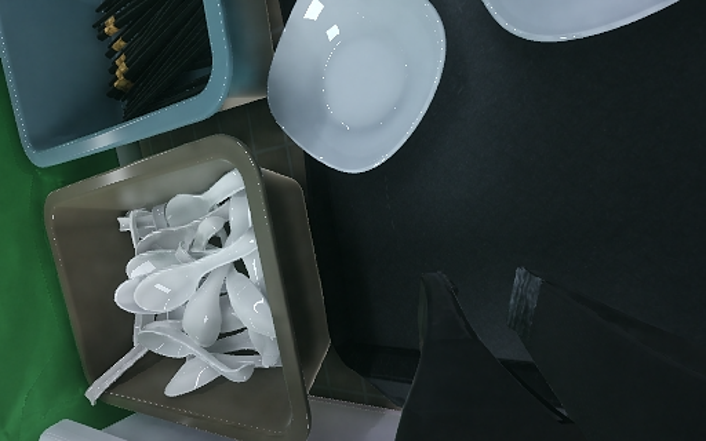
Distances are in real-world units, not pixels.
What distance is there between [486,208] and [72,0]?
482 millimetres

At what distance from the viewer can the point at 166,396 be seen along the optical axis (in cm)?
31.1

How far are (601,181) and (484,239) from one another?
2.96 inches

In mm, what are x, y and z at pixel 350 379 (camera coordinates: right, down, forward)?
(-2, 149, 310)

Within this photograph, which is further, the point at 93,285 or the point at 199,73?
the point at 93,285

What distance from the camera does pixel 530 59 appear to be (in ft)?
0.667

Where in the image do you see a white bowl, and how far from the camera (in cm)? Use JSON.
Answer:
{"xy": [355, 108], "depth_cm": 25.6}

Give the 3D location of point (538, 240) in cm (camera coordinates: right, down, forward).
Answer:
(12.1, 1.3, 21.7)

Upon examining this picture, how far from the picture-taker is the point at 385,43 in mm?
237

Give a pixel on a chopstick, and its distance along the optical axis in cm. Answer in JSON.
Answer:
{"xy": [155, 8], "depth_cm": 33.6}

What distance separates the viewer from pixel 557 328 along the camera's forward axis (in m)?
0.094

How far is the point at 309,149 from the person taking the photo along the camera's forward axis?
25.2cm

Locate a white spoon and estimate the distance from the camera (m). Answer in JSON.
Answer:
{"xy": [204, 328], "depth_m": 0.295}

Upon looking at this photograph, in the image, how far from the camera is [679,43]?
173mm

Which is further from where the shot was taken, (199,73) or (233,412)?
(199,73)

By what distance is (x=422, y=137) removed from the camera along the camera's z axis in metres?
0.240

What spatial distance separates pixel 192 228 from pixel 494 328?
27.9 cm

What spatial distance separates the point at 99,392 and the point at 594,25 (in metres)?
0.500

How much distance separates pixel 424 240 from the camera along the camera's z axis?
0.829 feet

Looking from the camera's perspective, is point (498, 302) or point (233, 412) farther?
point (233, 412)
